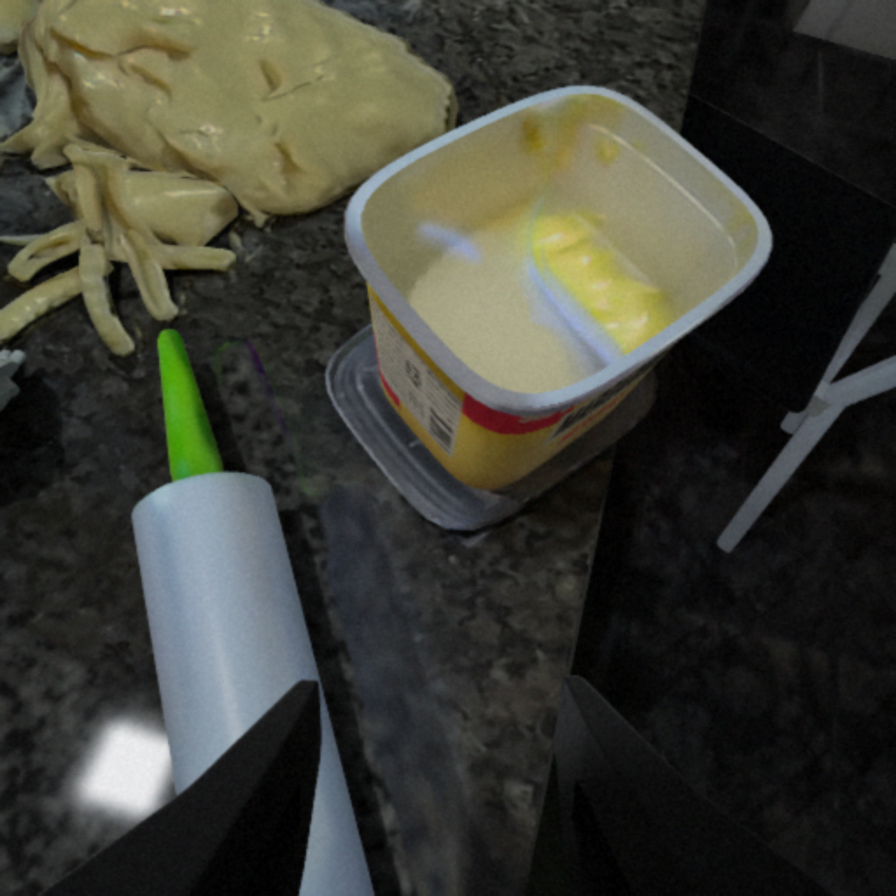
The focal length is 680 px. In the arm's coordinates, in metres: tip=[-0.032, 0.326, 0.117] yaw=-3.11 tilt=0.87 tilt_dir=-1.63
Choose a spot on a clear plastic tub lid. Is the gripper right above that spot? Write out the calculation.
Clear plastic tub lid: pixel (359, 354)
Going straight down, the gripper lands at: (389, 753)
Gap right in the picture: about -0.024 m
Gap up in the picture: about 0.163 m
Picture right, in the arm's axes = (cos(yaw), sin(yaw)) = (cos(-3.11), sin(-3.11)) = (-1.000, -0.032)
Picture up, in the arm's axes = (-sin(yaw), cos(yaw)) = (0.032, -1.000)
Move = gap right * picture right + gap up * picture up = -0.024 * (-1.000, -0.032) + 0.163 * (0.032, -1.000) = (0.029, -0.162) m
Goal = tip + move = (-0.032, 0.326) + (0.029, -0.162) = (-0.003, 0.164) m
Length of the move = sqrt(0.029^2 + (-0.162)^2) = 0.165 m
Lined up (within 0.02 m)? 0.165 >= 0.02, so no
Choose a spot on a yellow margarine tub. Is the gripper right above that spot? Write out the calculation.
Yellow margarine tub: pixel (466, 249)
Going straight down, the gripper lands at: (389, 753)
Gap right in the picture: about 0.017 m
Gap up in the picture: about 0.187 m
Picture right, in the arm's axes = (cos(yaw), sin(yaw)) = (cos(-3.11), sin(-3.11)) = (-1.000, -0.032)
Picture up, in the arm's axes = (-sin(yaw), cos(yaw)) = (0.032, -1.000)
Move = gap right * picture right + gap up * picture up = 0.017 * (-1.000, -0.032) + 0.187 * (0.032, -1.000) = (-0.011, -0.188) m
Goal = tip + move = (-0.032, 0.326) + (-0.011, -0.188) = (-0.043, 0.138) m
Length of the move = sqrt((-0.011)^2 + (-0.188)^2) = 0.188 m
Lined up (within 0.02 m)? 0.188 >= 0.02, so no
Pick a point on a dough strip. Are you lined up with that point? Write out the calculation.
Dough strip: pixel (91, 263)
Going straight down, the gripper lands at: (389, 753)
Gap right in the picture: about -0.142 m
Gap up in the picture: about 0.191 m
Picture right, in the arm's axes = (cos(yaw), sin(yaw)) = (cos(-3.11), sin(-3.11)) = (-1.000, -0.032)
Picture up, in the arm's axes = (-sin(yaw), cos(yaw)) = (0.032, -1.000)
Move = gap right * picture right + gap up * picture up = -0.142 * (-1.000, -0.032) + 0.191 * (0.032, -1.000) = (0.148, -0.186) m
Goal = tip + move = (-0.032, 0.326) + (0.148, -0.186) = (0.116, 0.140) m
Length of the move = sqrt(0.148^2 + (-0.186)^2) = 0.238 m
Lined up (within 0.02 m)? 0.238 >= 0.02, so no
